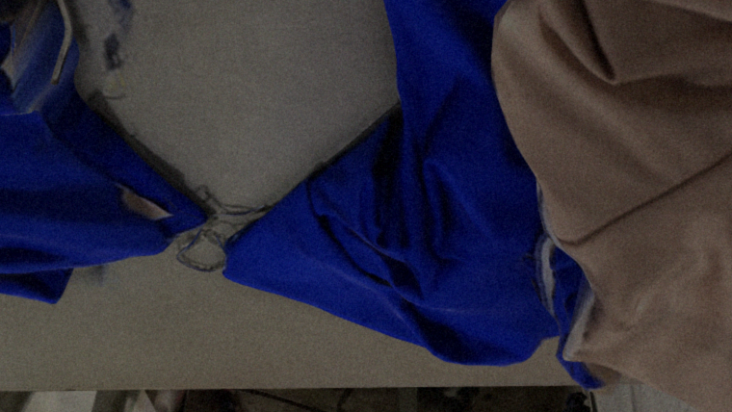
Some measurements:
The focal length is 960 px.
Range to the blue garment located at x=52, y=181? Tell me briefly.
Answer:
Roughly 15.7 inches from the viewpoint.
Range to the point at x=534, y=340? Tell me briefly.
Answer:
Roughly 17.6 inches from the viewpoint.
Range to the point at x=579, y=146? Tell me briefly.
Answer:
Roughly 9.3 inches from the viewpoint.
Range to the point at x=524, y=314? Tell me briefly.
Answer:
Roughly 16.9 inches from the viewpoint.
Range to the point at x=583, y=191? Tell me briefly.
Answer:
Roughly 9.6 inches from the viewpoint.
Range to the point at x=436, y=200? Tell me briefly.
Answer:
Roughly 14.7 inches from the viewpoint.
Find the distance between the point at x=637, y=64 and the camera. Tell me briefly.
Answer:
I'd estimate 8.3 inches.
